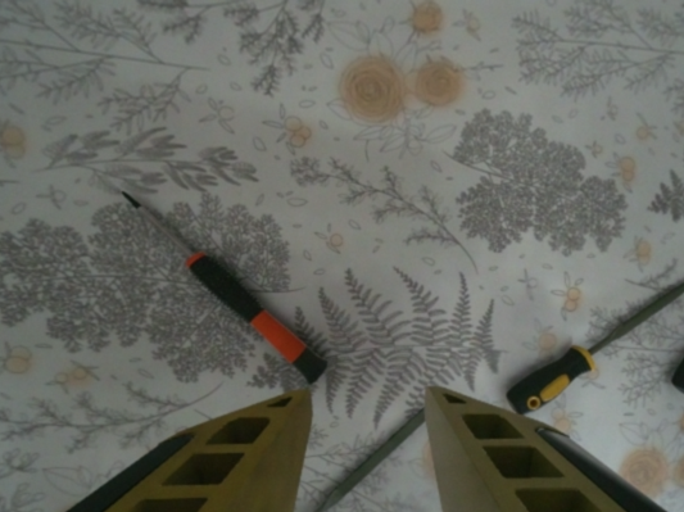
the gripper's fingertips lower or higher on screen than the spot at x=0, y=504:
Higher.
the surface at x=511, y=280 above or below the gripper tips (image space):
Above.
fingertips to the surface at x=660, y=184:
24.0 centimeters.
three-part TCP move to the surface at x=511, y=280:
9.3 centimeters to the right / 1.8 centimeters up / 7.6 centimeters forward.
